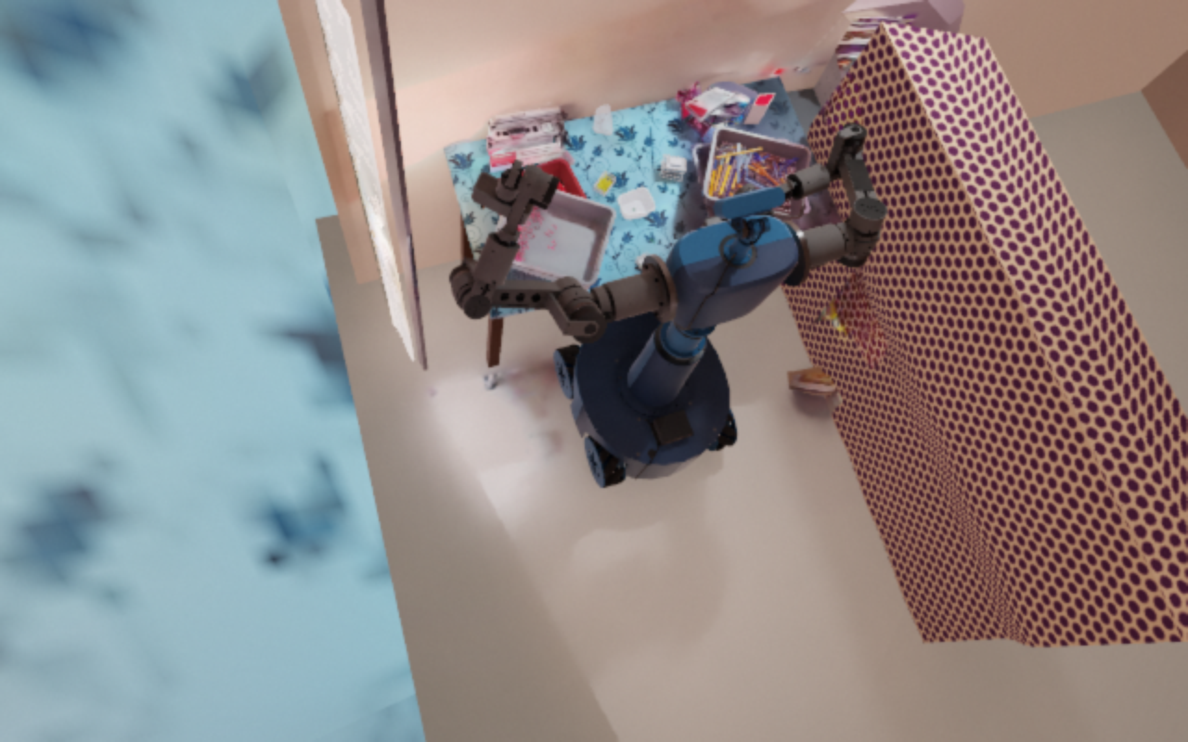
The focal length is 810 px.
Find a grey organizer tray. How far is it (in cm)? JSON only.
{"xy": [787, 153], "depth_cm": 244.0}
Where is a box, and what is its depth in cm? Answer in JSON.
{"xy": [502, 138], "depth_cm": 237.5}
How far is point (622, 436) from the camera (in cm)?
268.0
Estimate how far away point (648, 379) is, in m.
2.56
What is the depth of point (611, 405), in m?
2.71
